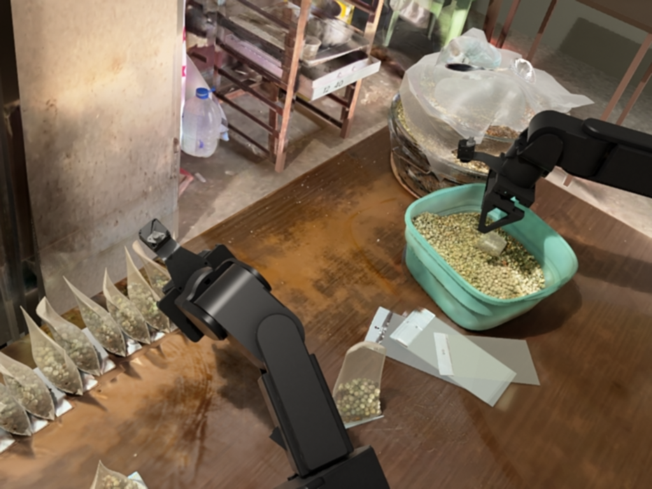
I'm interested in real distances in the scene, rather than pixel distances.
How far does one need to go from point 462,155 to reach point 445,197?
0.545 ft

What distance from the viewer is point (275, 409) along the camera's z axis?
58.1 centimetres

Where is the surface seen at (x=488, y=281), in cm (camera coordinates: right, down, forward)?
(28.1, 6.4, 106.1)

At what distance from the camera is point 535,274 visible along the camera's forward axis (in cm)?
109.9

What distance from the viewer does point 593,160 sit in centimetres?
88.3

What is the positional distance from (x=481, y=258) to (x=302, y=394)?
1.994 ft

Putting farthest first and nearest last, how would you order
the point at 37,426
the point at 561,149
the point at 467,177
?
the point at 467,177 → the point at 561,149 → the point at 37,426

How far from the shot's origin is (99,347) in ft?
2.856

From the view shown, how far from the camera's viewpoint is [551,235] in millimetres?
1077

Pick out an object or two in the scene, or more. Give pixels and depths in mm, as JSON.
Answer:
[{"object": "filled bean bag", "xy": [59, 377], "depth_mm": 768}, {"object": "teal green plastic tub", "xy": [484, 312], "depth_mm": 957}]

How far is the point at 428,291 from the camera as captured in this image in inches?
41.40

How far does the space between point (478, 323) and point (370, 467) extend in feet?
1.541

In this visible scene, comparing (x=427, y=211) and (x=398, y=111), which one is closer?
(x=427, y=211)

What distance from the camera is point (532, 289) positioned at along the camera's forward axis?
3.560 ft

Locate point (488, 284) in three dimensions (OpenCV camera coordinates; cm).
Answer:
(28.0, 6.9, 105.7)

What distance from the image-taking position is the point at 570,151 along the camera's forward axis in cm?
88.2

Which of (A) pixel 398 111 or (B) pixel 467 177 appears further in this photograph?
(A) pixel 398 111

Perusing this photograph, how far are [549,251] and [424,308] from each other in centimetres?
25.6
